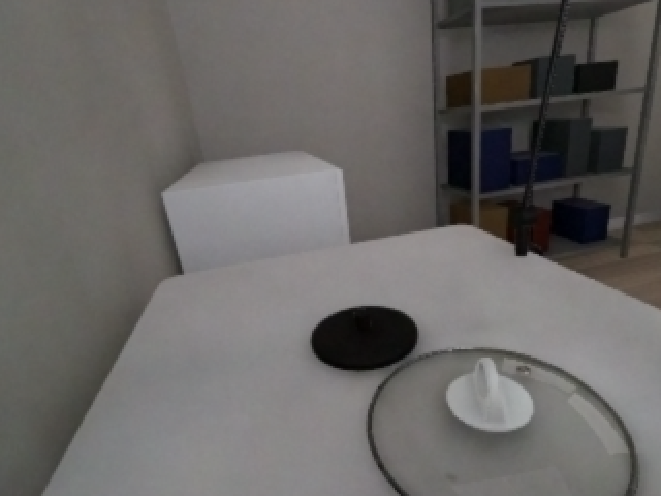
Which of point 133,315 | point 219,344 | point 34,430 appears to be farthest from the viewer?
point 133,315

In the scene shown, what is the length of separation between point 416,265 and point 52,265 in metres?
0.486

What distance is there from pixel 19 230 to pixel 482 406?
0.470m

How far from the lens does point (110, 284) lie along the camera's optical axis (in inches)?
23.73

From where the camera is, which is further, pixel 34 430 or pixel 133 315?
pixel 133 315

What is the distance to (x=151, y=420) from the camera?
0.355m

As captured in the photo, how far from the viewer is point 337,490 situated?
0.258 metres

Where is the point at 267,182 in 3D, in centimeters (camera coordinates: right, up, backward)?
(-14.2, 15.1, -96.9)

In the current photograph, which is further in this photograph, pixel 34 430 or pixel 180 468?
pixel 34 430

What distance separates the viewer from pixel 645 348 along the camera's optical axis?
1.140ft

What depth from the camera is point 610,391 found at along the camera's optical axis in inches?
11.94

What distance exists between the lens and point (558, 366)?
34.1cm

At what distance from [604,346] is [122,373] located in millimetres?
509

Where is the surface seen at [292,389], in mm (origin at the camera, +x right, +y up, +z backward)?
(-31, -141, -367)

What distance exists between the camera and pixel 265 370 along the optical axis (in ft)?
1.318

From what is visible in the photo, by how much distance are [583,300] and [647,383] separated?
0.152m

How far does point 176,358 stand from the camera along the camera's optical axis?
0.449 m
